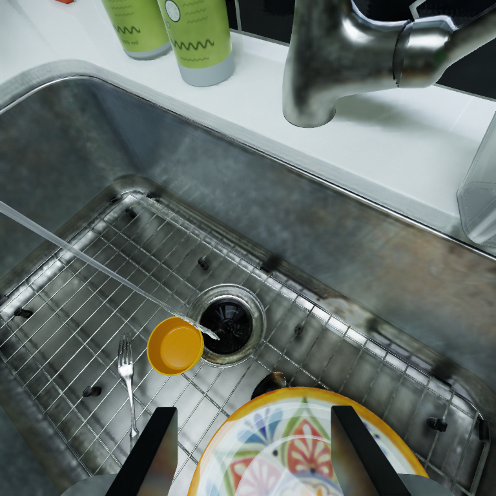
**Do the fingers need to come up or go down in the wrist cam's view to aim at the sink grid at (482,434)?**
down

**tool tip to the green bottle at (198,26), distance please
In m, please.**
0.305 m

**In the direction the gripper is pointing, how far off is the sink grid at (482,434)? In m, please.**
0.202 m

**What's the left-right, up-down, front-back correction to get the jaws on the point at (460,117)? In m, please.**
0.180 m to the right; 0.180 m up; 0.129 m forward

**How much more forward travel do the fingers need to be level with the metal fork? In m, please.**
0.261 m

**By how much, and which way, is the metal fork off to the side of the gripper? In m, please.**
0.166 m to the left

**What distance along the pointing axis separates the jaws from the point at (263,467)? In m, please.**
0.202 m

